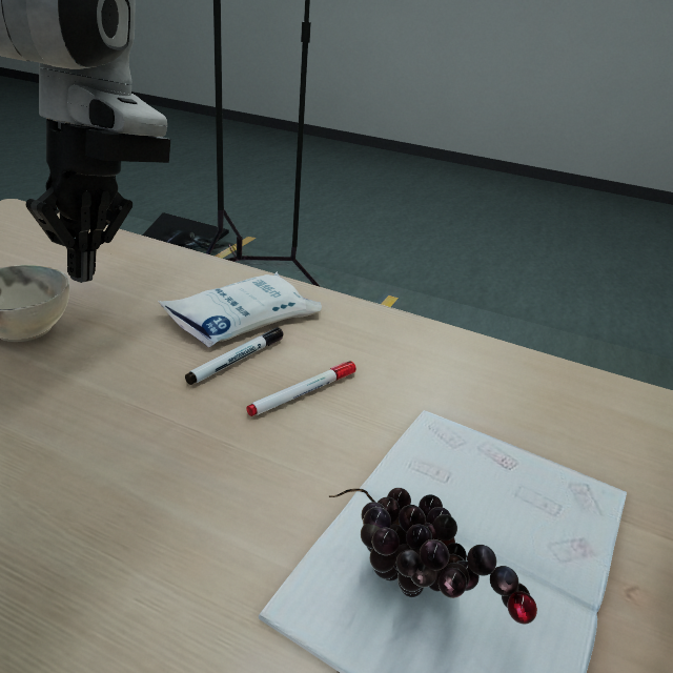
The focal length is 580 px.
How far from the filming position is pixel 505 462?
1.869ft

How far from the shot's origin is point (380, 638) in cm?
40.5

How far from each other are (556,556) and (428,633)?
0.137m

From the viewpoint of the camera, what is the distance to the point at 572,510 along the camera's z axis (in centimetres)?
52.3

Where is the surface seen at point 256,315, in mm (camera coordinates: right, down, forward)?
(-102, -26, 735)

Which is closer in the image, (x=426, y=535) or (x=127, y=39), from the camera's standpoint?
(x=426, y=535)

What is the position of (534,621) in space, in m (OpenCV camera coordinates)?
(0.145, 0.209, 0.425)

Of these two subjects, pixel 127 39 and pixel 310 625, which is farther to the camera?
pixel 127 39

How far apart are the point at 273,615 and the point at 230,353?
1.057ft

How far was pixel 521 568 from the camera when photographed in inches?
18.32

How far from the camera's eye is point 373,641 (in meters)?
0.403

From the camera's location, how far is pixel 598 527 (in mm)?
508

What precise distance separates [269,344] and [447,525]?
0.359m

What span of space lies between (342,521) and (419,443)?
131mm

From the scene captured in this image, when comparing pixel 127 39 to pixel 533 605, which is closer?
pixel 533 605

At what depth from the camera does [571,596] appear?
44.8 centimetres

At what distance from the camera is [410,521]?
417mm
